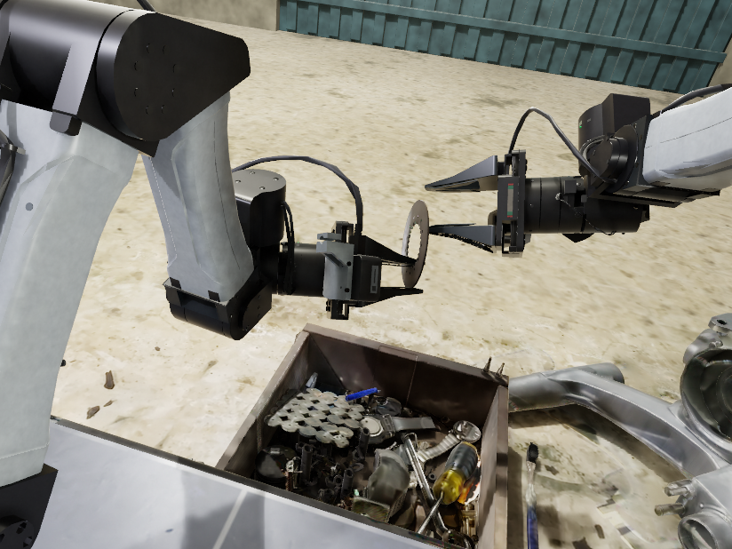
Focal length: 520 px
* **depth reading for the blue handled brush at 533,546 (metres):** 0.621
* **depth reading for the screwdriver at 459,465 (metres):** 0.646
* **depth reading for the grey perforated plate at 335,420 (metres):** 0.660
